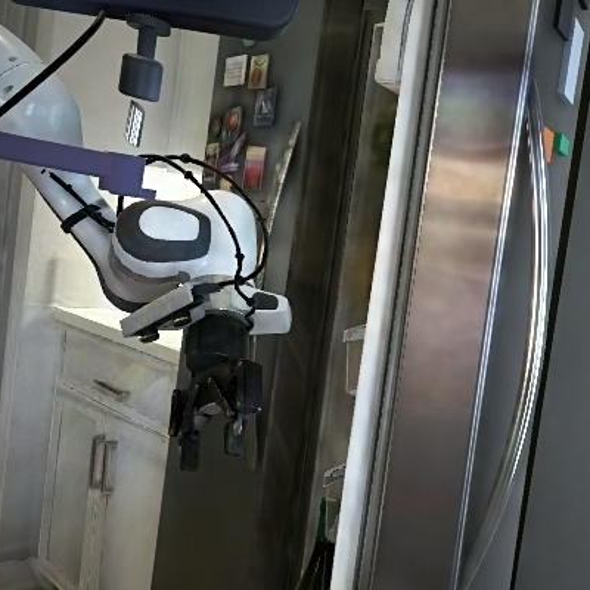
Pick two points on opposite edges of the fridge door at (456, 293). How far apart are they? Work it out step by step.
Actual size ≈ 20.9 cm
Edges: (372, 281), (550, 307)
Size in pixels = sqrt((550 - 372)^2 + (307 - 281)^2) = 180 px
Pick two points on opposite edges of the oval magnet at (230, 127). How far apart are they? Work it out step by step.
Actual size ≈ 8.7 cm
Edges: (228, 147), (233, 107)
Size in pixels = sqrt((233 - 228)^2 + (147 - 107)^2) = 40 px
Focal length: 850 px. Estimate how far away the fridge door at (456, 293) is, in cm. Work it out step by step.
Distance = focal length * actual size / size in pixels = 850 * 20.9 / 180 = 98.7 cm
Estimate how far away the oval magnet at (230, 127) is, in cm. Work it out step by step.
Distance = focal length * actual size / size in pixels = 850 * 8.7 / 40 = 184.9 cm
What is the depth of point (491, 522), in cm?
92.3
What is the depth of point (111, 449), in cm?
237.4
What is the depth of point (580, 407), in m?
1.25
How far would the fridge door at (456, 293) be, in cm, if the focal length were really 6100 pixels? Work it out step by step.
Distance = focal length * actual size / size in pixels = 6100 * 20.9 / 180 = 708.3 cm
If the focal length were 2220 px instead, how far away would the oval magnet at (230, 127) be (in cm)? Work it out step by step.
Distance = focal length * actual size / size in pixels = 2220 * 8.7 / 40 = 482.9 cm
